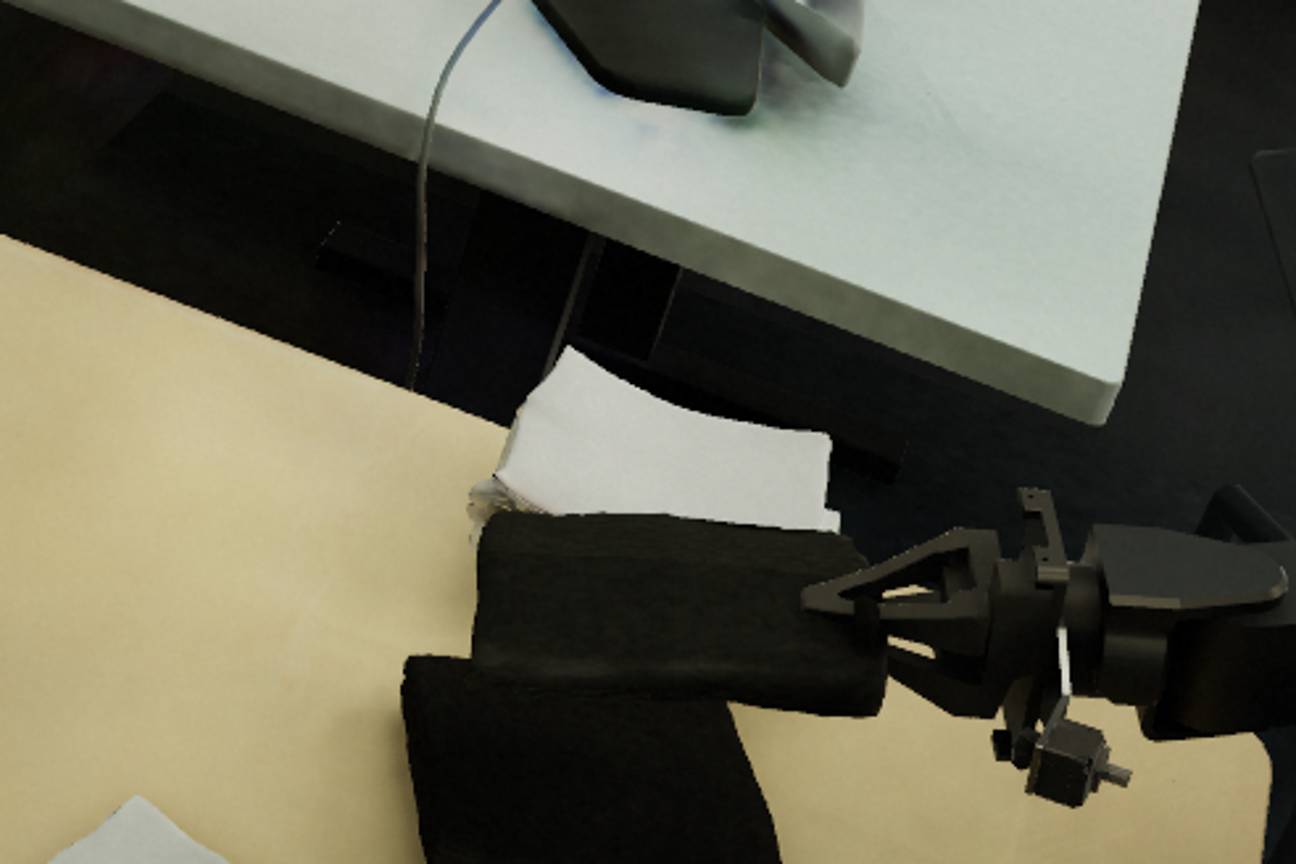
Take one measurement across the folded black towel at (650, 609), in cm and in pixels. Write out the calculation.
Actual size ≈ 16.8 cm
Edge pixels: (476, 599), (879, 623)
Size in pixels = sqrt((879 - 476)^2 + (623 - 599)^2) = 404 px
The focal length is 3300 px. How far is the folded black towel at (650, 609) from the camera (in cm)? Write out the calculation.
Distance = focal length * actual size / size in pixels = 3300 * 16.8 / 404 = 137.2 cm
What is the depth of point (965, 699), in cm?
137.8
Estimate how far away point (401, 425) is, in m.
1.74
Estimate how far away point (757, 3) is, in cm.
220.6
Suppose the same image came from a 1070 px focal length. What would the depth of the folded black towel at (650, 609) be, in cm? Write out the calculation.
Distance = focal length * actual size / size in pixels = 1070 * 16.8 / 404 = 44.5 cm
